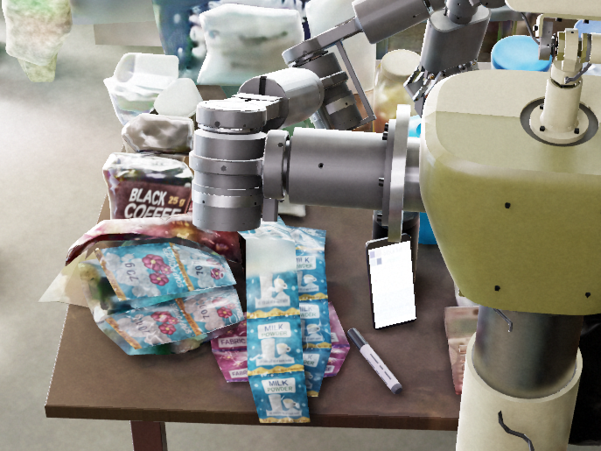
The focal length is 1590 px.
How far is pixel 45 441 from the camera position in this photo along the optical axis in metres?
3.244

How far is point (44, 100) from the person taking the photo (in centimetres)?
402.2

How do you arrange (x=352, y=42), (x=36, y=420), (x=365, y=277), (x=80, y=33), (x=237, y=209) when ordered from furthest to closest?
(x=80, y=33) > (x=36, y=420) > (x=352, y=42) > (x=365, y=277) > (x=237, y=209)

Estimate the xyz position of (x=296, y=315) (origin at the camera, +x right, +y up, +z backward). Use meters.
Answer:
(-0.007, -0.138, -2.433)

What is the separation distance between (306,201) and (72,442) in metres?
1.488

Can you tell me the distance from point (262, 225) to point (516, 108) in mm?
779

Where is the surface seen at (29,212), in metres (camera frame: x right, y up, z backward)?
(-0.632, 0.031, -3.729)

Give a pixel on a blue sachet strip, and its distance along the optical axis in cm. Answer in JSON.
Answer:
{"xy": [279, 315], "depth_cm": 243.6}

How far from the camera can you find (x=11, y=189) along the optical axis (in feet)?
12.419

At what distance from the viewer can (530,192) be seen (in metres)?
1.785

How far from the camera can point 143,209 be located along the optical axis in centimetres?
257.0

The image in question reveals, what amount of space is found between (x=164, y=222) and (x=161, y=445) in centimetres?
39.7

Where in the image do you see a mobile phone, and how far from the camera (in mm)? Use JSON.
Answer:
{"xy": [399, 307], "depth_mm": 2481}

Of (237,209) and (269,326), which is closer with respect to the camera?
(237,209)

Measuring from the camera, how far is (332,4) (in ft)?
8.713

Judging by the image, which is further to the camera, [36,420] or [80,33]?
[80,33]

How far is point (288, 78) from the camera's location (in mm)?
2040

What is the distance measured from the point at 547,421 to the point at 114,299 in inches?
29.30

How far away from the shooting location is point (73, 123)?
155.87 inches
